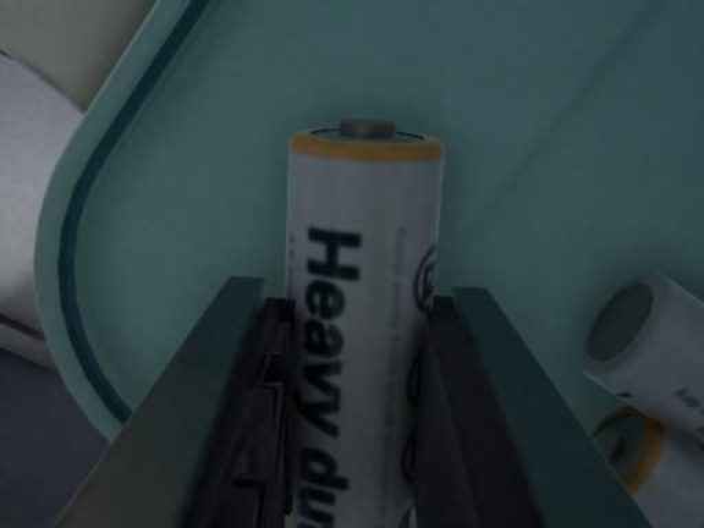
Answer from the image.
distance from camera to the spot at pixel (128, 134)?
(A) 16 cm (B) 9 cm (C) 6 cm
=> B
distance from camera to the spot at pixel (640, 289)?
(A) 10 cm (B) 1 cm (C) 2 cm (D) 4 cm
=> A
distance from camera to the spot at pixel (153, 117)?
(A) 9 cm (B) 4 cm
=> A
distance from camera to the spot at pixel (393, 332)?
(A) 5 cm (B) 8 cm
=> B
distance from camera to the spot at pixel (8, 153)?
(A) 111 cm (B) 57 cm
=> B
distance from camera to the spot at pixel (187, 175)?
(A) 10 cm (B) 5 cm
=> A
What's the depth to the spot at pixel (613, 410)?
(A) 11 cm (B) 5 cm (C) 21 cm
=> A
